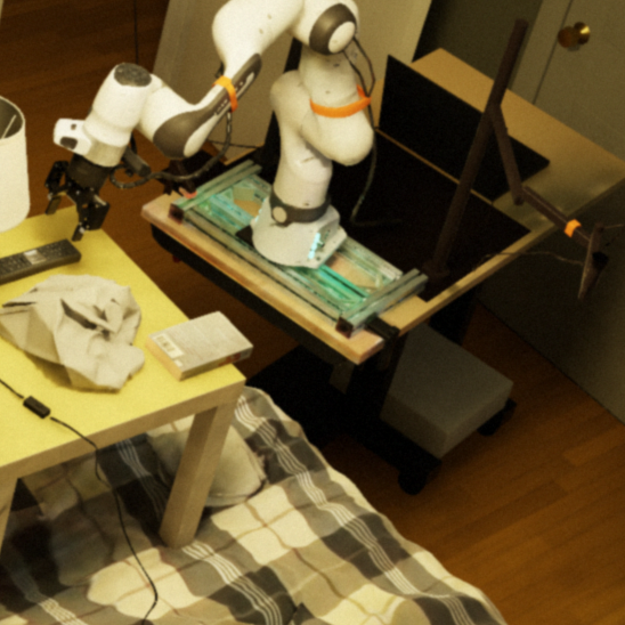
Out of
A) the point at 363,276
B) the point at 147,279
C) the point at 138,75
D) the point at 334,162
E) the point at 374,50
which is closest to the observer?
the point at 138,75

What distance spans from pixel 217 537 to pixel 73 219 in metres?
0.685

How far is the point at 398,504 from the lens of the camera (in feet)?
17.850

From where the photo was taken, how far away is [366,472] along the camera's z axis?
5504mm

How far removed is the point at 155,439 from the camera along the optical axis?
4.390m

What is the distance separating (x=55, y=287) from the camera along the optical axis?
3.972 metres

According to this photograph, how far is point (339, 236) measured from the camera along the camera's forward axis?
15.356 ft

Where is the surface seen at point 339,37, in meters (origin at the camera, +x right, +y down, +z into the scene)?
(0.050, -0.519, 4.087)

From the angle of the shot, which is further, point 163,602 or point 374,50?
point 374,50

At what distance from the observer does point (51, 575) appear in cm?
412.9

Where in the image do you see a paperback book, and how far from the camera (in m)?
(189, 357), 3.960 m

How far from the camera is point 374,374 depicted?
17.565 ft

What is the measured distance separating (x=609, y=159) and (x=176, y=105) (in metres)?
1.679

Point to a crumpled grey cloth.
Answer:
[90, 334]

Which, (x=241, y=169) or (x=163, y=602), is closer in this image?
(x=163, y=602)

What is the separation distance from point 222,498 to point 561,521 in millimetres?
1481

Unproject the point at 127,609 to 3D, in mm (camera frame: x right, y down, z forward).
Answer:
(-348, 559, 4072)

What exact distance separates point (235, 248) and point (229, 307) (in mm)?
1296

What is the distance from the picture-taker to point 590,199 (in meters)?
5.128
